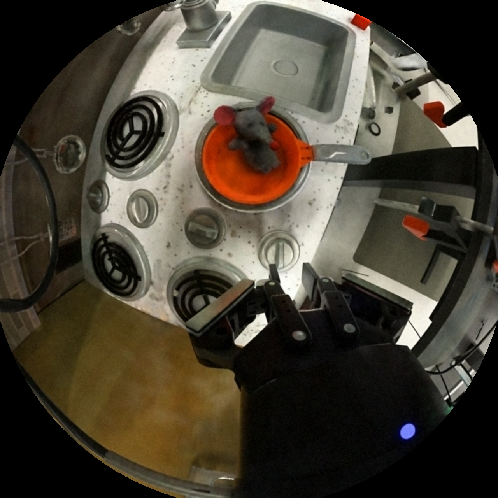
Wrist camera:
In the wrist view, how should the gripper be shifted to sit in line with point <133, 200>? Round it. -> 18cm to the left and 7cm up.
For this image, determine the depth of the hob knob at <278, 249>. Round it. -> 20cm.
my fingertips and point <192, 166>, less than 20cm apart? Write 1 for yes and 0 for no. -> 1
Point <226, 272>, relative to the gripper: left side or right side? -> Left.
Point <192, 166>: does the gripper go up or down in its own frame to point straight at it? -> Up.
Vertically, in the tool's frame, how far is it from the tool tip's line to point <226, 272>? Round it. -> 2cm down.
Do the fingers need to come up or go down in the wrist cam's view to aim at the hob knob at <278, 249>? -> Up.
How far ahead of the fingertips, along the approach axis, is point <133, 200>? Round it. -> 3cm.
